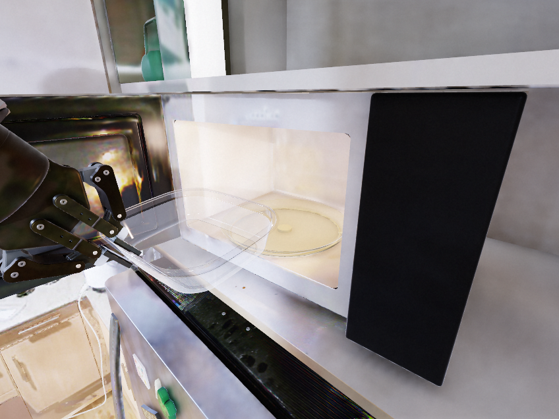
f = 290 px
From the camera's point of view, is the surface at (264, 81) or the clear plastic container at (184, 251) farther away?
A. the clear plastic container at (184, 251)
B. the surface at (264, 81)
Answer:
A
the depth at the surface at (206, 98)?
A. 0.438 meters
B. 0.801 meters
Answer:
A
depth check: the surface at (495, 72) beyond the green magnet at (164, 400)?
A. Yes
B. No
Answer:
B
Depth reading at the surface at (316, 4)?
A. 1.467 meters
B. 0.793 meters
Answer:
B
